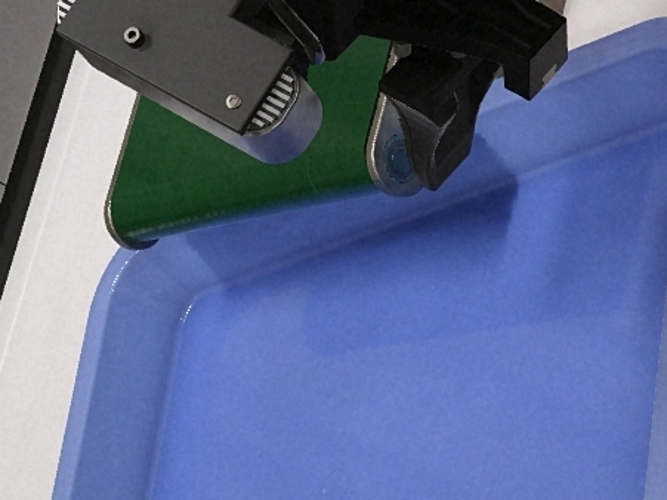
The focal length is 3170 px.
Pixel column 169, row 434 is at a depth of 47.8 inches.
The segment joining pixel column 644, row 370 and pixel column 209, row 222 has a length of 7.9 inches.
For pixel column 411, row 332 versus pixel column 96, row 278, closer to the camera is pixel column 411, row 332.
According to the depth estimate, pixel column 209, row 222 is 45.6 inches from the camera.
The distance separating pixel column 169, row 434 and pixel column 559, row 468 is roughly 8.8 inches.
